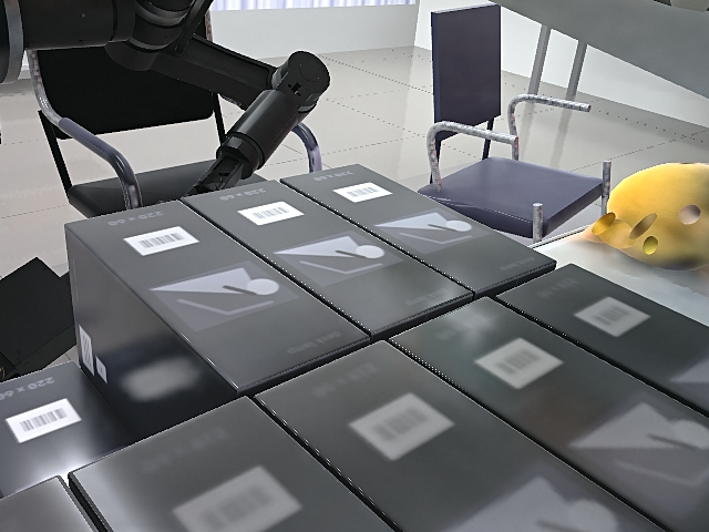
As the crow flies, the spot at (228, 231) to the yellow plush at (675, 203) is 57.2 cm.
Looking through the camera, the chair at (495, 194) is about 207.4 cm away.
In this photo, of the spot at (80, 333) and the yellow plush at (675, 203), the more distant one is the yellow plush at (675, 203).
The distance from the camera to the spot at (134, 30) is 94.1 cm.
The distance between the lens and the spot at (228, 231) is 41.9 cm.
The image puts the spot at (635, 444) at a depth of 28.1 cm.
